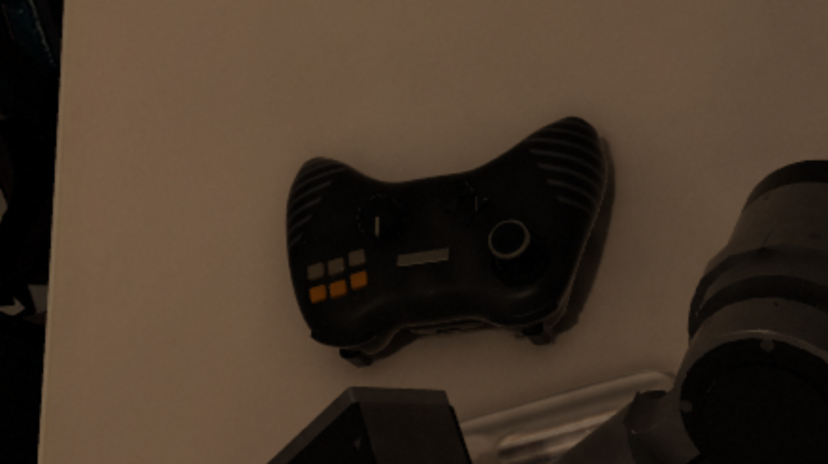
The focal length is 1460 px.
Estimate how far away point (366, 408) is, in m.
0.479
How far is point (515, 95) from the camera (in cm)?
72.2
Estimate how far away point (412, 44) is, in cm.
75.8
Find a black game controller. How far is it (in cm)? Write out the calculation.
Location: (359, 298)
Edges: (290, 273), (593, 225)
Size in the image = sqrt((593 - 290)**2 + (273 - 225)**2) = 307 px
Actual size ~ 13.9 cm
Distance = focal length * actual size / size in the image = 1460 * 13.9 / 307 = 66.1 cm
